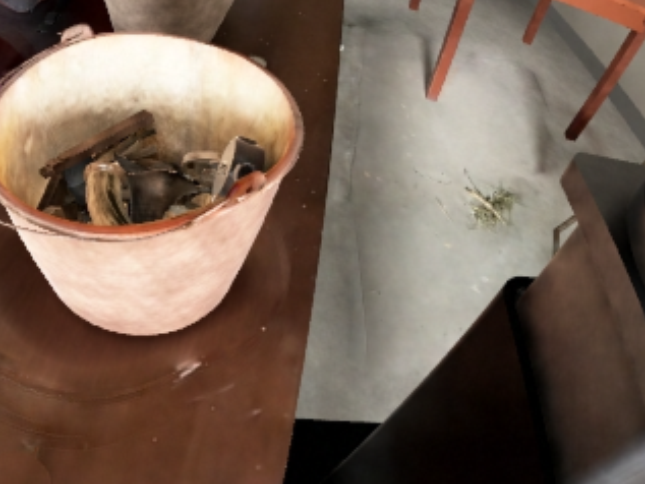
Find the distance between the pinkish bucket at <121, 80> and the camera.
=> Approx. 49.0 centimetres.
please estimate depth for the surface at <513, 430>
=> Approx. 27.0 centimetres.
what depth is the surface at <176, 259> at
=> Approx. 39.0 centimetres.
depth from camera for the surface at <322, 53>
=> Approx. 86.5 centimetres.
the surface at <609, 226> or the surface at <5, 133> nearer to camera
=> The surface at <609, 226>.
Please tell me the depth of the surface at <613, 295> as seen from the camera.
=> Approx. 21.1 centimetres.
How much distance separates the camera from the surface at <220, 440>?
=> Approx. 44.5 centimetres.
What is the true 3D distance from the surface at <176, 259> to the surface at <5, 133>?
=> Approx. 17.4 centimetres.
